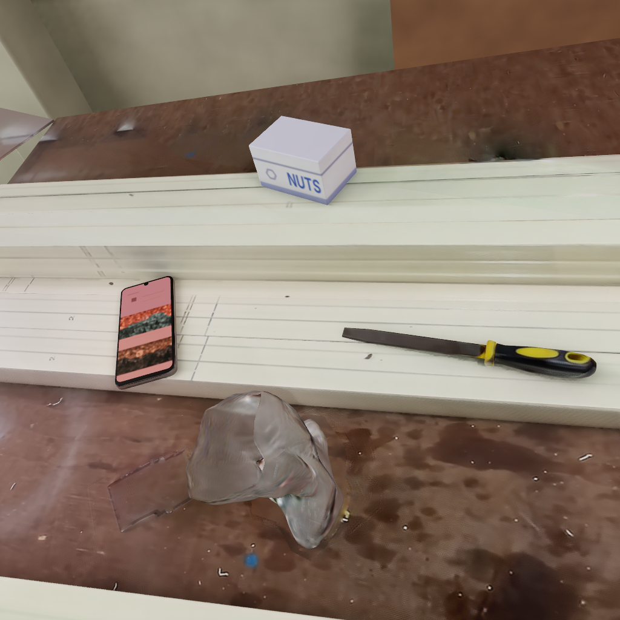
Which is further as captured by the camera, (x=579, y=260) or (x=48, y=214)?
(x=48, y=214)

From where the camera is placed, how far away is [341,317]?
60.8 cm

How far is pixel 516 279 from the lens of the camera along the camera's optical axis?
58.5 centimetres

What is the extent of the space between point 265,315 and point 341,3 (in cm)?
121.4

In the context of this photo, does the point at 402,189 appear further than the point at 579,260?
Yes

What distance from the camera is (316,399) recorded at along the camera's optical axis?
57.2 cm

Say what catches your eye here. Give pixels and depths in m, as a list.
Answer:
- flat file [558,363]: 0.494 m
- white extrusion [597,183]: 0.670 m
- crumpled translucent bag [243,430]: 0.521 m
- smartphone [145,310]: 0.667 m

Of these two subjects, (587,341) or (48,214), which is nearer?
(587,341)

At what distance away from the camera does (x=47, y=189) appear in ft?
3.030

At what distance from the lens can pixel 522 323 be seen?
555 millimetres

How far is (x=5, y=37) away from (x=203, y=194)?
1.072 meters

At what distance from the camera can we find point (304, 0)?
1459mm

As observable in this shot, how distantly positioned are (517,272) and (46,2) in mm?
1659

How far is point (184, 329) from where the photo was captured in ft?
2.117

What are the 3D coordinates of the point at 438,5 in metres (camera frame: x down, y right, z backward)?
(-0.750, 0.316, -1.252)

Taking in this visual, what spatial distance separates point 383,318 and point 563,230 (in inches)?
8.46

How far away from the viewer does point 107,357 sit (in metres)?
0.638

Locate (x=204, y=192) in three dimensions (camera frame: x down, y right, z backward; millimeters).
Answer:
(-192, -171, -828)
